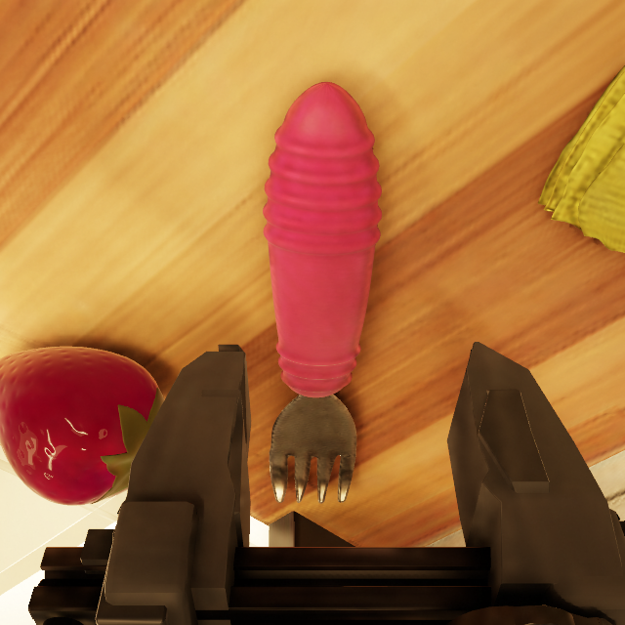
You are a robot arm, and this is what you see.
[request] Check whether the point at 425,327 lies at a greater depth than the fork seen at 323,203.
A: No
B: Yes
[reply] B
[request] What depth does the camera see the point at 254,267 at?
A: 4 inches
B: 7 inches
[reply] B
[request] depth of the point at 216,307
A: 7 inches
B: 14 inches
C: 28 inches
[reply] A
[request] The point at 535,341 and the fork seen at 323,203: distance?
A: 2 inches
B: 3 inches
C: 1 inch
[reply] B
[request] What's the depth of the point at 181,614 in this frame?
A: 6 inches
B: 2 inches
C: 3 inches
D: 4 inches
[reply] D
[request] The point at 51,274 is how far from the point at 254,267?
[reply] 2 inches.
